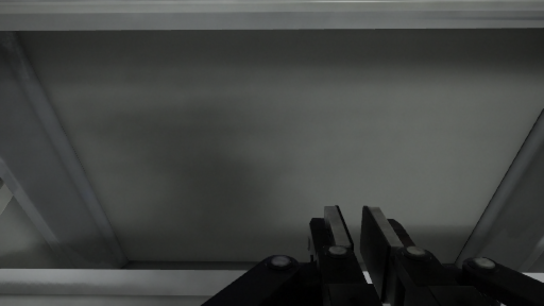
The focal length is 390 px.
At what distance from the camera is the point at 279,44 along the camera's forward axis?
0.336m

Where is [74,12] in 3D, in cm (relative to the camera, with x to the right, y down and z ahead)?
(-8.9, -6.4, 17.7)

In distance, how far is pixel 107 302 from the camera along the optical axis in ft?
0.911

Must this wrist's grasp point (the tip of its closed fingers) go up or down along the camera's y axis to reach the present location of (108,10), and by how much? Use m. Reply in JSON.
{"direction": "up", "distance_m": 0.097}

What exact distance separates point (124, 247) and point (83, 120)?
23.1 centimetres

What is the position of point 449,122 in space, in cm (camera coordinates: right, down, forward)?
(17.8, -3.0, 39.1)

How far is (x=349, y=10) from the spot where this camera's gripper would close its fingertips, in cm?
9.6

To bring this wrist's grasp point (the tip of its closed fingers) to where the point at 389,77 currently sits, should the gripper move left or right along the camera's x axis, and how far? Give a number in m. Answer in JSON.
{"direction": "right", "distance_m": 0.074}

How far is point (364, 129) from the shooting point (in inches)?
15.70

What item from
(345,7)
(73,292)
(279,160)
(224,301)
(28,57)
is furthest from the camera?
(279,160)

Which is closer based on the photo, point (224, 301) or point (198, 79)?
point (224, 301)

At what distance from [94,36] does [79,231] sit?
24.5 centimetres

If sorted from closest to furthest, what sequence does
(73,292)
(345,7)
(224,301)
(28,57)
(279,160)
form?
(224,301), (345,7), (73,292), (28,57), (279,160)

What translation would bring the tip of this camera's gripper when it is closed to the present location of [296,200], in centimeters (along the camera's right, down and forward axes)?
(-0.3, 2.5, 31.1)

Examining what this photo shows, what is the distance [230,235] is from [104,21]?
0.388 m

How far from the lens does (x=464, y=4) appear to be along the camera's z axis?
0.564ft

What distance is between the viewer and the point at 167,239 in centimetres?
54.2

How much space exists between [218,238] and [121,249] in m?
0.142

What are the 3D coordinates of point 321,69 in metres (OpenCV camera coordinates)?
(0.044, -0.075, 0.352)

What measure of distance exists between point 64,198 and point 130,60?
18.7 cm

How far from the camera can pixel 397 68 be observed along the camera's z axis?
0.350 meters

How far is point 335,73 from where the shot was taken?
0.355m

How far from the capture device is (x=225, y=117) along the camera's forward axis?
0.392 meters

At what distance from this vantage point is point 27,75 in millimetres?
354

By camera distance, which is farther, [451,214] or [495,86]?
[451,214]

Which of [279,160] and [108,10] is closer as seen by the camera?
[108,10]

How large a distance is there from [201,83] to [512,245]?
396 mm
